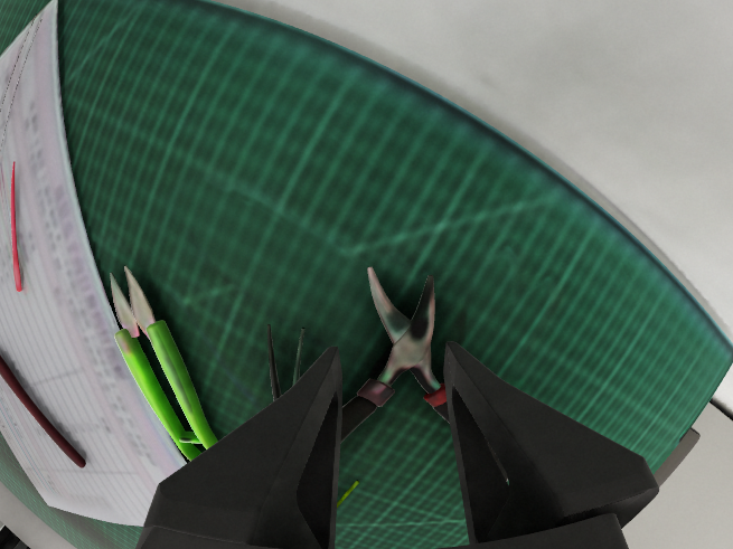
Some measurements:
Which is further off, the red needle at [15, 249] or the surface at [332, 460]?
The red needle at [15, 249]
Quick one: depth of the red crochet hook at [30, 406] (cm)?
Around 14.0 centimetres
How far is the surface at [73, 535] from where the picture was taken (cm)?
Around 19.0 centimetres
